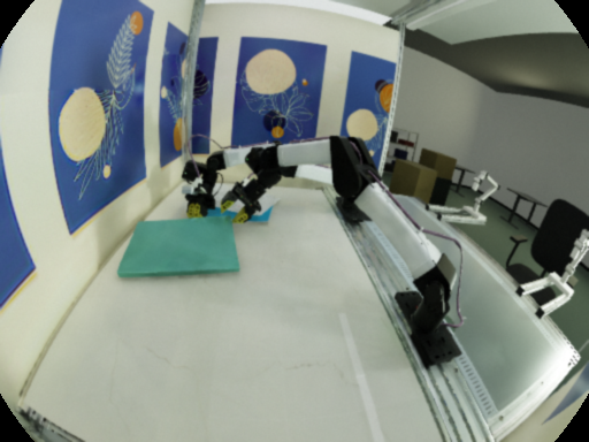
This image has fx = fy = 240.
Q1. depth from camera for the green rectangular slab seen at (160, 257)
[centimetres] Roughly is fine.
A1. 52 cm

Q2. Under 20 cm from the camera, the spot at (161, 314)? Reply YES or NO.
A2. NO

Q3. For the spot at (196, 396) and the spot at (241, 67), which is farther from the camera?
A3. the spot at (241, 67)

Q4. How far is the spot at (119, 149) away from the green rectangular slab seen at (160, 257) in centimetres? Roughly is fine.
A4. 34 cm

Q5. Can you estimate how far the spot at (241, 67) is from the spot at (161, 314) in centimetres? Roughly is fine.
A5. 106 cm

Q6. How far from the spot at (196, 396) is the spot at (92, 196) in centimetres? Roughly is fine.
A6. 51 cm

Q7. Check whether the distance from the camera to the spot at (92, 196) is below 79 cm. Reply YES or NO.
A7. YES

